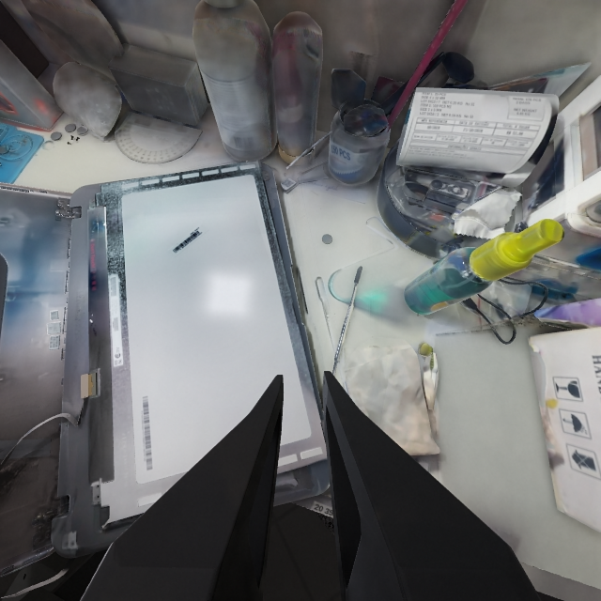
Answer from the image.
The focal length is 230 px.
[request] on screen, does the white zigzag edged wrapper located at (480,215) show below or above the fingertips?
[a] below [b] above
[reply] b
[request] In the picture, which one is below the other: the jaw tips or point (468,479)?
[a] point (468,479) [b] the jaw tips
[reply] a
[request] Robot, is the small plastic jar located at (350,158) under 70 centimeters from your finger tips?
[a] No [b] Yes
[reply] b
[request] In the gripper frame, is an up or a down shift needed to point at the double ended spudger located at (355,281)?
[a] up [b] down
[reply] b
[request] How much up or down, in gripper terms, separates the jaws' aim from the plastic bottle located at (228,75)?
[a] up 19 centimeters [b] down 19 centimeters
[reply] a
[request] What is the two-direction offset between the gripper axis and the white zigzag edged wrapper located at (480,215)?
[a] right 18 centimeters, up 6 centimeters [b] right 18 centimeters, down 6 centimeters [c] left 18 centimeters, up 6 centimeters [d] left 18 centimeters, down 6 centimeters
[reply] a
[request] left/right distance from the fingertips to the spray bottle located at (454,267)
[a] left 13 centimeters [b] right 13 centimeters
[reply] b
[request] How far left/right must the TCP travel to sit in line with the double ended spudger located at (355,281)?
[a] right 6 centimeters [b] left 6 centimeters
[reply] a
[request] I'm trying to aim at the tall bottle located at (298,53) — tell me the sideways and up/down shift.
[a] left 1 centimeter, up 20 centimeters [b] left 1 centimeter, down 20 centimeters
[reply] a
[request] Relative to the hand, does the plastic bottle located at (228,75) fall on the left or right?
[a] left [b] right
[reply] a
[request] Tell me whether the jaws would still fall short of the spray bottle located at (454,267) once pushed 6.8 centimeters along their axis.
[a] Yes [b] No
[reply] a
